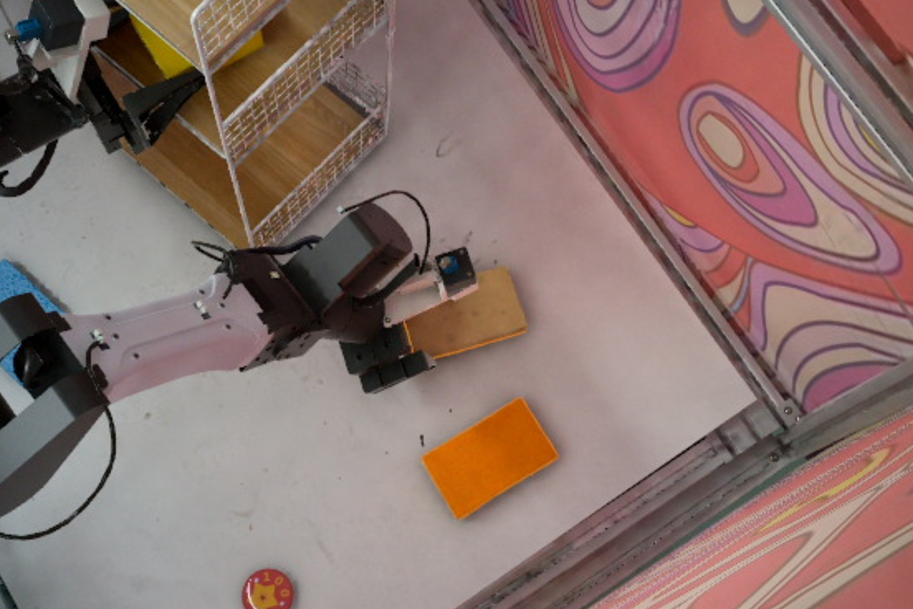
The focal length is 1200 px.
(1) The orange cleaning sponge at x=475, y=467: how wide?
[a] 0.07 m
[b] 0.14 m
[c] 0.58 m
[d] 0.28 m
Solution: a
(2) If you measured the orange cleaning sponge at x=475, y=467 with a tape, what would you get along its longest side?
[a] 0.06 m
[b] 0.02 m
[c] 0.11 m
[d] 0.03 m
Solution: c
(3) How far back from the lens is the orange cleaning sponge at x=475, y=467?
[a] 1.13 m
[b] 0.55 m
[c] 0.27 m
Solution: a
